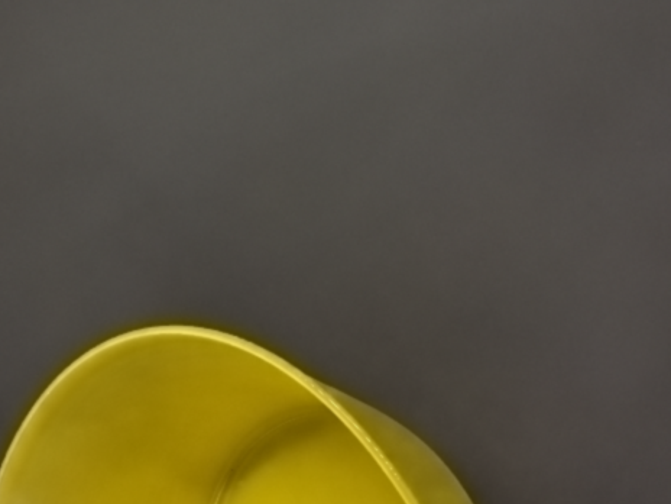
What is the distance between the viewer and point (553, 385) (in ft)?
0.698

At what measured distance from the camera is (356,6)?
0.274 meters

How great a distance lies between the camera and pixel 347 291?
250 millimetres

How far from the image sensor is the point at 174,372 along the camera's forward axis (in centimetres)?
18.2

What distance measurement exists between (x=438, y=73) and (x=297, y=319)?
0.122m

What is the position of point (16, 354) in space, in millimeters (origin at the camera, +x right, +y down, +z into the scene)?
(-135, 45, 301)

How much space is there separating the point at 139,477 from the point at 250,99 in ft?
0.532

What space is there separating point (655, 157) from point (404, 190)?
104 millimetres

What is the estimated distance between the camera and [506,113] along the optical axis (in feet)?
0.785

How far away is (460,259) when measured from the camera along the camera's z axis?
23.5cm

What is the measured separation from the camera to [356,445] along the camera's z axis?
0.193m

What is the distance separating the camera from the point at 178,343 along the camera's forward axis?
162 millimetres

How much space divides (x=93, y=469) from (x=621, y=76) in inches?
9.39

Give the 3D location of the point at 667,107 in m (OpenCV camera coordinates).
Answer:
(0.135, -0.059, 0.215)

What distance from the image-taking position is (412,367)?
0.234m

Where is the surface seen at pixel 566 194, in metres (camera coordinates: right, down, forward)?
(0.094, -0.023, 0.224)
